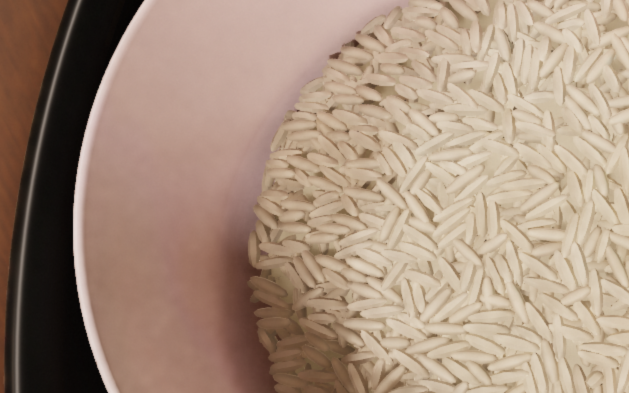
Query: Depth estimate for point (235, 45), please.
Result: Point (235, 45) sits about 24.1 cm away.
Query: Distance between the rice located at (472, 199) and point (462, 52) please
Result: roughly 2.7 cm
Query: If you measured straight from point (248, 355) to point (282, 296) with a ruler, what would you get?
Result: Best guess: 1.1 cm.
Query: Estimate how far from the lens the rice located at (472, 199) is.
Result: About 23.4 cm.
